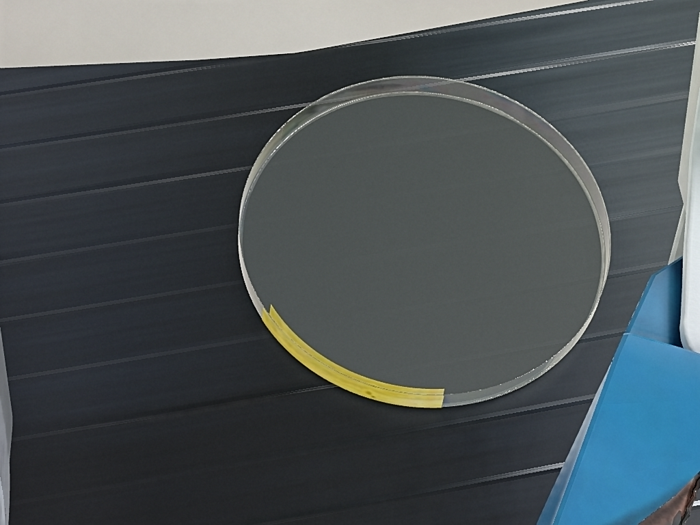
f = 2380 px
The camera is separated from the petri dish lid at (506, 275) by 585 mm.
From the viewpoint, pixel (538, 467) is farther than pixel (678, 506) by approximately 165 mm.
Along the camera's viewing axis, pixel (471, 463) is 559 mm out.
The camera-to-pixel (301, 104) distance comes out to 608 mm.
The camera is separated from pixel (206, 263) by 582 mm.
